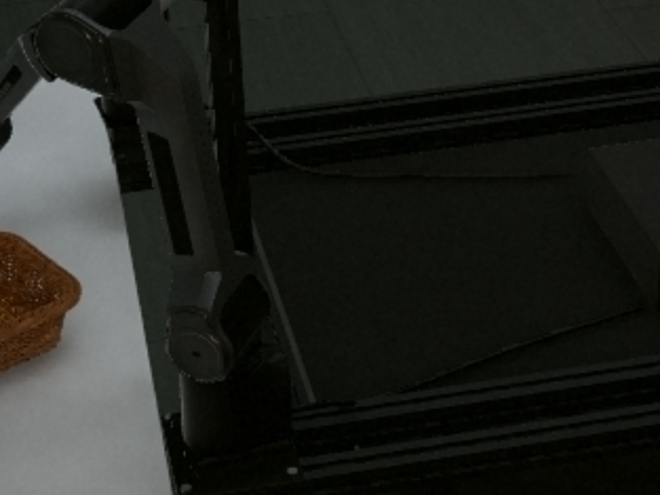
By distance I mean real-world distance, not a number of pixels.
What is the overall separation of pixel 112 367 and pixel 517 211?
1.574ft

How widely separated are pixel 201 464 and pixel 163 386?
1488 mm

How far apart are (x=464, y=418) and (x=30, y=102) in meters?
0.920

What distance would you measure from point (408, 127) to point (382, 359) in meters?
0.439

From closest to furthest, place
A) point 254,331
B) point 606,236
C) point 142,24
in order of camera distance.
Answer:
point 142,24 < point 254,331 < point 606,236

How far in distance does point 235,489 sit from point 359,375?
0.237 meters

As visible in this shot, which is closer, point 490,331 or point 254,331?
point 254,331

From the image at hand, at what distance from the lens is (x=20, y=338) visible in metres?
1.937

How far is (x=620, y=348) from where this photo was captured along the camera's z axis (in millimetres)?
1869

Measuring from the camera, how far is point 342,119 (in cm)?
226.3

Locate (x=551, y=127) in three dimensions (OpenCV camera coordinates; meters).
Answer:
(0.261, -0.142, 2.248)

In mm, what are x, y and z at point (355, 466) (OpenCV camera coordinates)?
(22, 194, 1688)

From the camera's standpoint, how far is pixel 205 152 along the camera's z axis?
153.9 cm

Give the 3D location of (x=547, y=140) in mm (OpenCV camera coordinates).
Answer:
(254, -126, 2232)

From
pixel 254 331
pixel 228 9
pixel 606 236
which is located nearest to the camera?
pixel 254 331

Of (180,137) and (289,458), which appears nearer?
(180,137)

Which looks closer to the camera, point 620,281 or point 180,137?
point 180,137

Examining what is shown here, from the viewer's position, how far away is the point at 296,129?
2263 mm

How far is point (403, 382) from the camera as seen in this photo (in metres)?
1.833

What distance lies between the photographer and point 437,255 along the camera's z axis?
79.70 inches

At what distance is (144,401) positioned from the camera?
6.257ft

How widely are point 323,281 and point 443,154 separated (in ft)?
0.975

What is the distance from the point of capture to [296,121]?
2251mm
